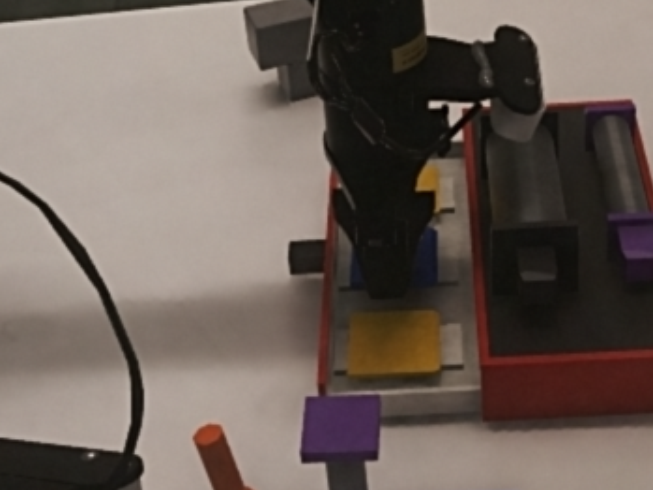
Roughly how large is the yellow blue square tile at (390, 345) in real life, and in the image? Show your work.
Physical size: about 5.0 cm
Endpoints: (348, 345), (439, 345)
Size in the image = 439 - 348 = 91 px
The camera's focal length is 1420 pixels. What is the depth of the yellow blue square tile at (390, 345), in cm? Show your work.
Distance from the camera = focal length * physical size / size in the image = 1420 * 5.0 / 91 = 78.0 cm
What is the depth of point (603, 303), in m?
0.753
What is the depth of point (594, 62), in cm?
103.1
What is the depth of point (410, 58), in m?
0.725
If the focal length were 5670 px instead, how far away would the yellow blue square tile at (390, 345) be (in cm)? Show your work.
Distance from the camera = focal length * physical size / size in the image = 5670 * 5.0 / 91 = 311.5 cm
